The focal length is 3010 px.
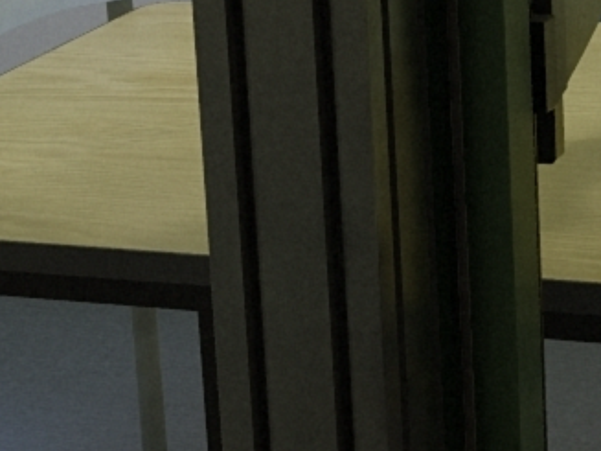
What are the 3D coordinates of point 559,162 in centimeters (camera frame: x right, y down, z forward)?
(15.6, -3.8, 181.3)

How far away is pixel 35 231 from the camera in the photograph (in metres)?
1.74

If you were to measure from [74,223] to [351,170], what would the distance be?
20.26 inches

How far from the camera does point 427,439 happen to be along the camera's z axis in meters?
1.33

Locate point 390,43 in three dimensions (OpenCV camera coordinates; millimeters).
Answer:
(38, -76, 1262)

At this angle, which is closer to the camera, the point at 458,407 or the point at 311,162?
the point at 311,162

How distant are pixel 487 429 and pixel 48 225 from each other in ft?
1.52

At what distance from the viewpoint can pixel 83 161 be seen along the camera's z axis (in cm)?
188.6

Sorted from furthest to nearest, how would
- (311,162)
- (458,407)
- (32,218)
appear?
1. (32,218)
2. (458,407)
3. (311,162)

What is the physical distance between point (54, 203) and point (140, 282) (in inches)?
3.06

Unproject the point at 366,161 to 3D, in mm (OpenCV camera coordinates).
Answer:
(28, -27, 1255)

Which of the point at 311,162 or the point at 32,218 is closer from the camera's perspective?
the point at 311,162

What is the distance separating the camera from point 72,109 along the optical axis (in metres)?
2.02

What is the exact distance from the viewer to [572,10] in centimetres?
139.9

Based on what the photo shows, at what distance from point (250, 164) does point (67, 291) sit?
512 mm

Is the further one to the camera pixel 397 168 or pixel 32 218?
pixel 32 218

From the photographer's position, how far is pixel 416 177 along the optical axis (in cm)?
129.9

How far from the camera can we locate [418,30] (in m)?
1.29

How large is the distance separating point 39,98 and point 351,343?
0.81m

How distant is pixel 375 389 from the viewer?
1283 mm

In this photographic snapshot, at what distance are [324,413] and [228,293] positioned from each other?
0.07 meters

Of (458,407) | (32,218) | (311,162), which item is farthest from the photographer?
(32,218)

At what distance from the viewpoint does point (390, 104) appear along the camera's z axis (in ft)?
4.17
